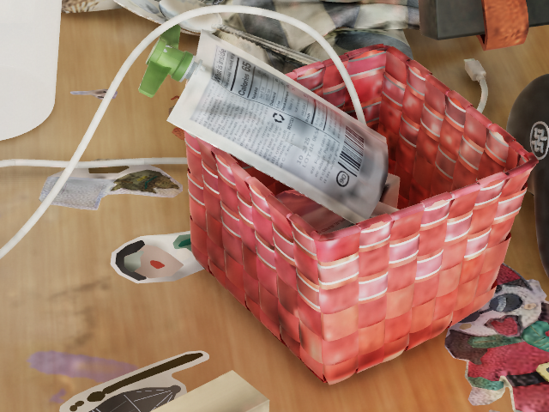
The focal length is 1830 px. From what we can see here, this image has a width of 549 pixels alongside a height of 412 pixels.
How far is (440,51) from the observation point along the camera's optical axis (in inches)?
43.89

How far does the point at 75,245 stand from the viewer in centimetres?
93.5

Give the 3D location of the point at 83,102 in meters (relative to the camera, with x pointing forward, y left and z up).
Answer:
(1.049, 0.109, 0.059)

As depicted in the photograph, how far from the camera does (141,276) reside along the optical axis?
915 millimetres

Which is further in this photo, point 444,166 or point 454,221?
point 444,166

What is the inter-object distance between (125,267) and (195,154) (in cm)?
7.9

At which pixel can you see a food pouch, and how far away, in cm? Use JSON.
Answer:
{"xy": [270, 131], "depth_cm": 86.7}

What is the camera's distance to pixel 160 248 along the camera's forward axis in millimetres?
935

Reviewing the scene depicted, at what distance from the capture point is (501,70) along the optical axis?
43.24 inches

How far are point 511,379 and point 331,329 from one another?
0.095 metres

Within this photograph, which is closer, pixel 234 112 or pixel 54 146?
pixel 234 112

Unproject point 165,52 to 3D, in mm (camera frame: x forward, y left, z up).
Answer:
(869, 52, 73)

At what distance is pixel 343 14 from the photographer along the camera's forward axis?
1.085m

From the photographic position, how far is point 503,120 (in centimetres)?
105.2

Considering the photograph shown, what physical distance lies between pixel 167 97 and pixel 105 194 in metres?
0.105

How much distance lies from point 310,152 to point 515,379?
0.474ft

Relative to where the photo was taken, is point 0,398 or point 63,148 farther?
point 63,148

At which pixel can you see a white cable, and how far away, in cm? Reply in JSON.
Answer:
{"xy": [254, 11], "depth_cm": 90.7}

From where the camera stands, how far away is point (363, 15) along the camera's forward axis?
108.7 centimetres
